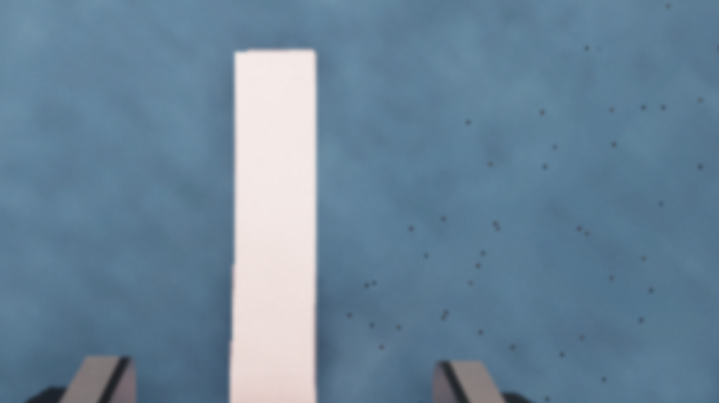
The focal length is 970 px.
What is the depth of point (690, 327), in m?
0.184
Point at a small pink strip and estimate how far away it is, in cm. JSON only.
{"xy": [280, 300], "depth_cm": 17.8}
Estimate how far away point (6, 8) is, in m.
0.182
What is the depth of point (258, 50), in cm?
18.4
